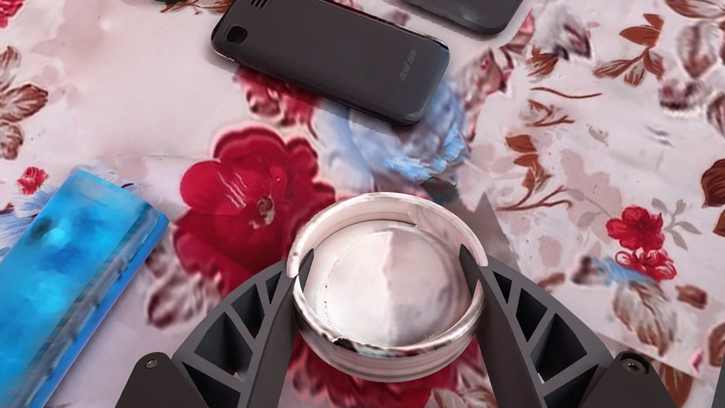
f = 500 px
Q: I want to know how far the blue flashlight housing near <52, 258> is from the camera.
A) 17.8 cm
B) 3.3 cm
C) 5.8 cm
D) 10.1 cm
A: A) 17.8 cm
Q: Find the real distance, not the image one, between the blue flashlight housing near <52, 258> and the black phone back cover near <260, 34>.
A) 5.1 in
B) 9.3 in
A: A) 5.1 in
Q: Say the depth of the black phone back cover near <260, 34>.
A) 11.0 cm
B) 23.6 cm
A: B) 23.6 cm
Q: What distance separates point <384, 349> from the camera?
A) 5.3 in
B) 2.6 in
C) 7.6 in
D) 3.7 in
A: A) 5.3 in
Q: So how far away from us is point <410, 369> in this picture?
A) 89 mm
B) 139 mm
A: B) 139 mm
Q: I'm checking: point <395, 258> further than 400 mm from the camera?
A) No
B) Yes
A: A) No
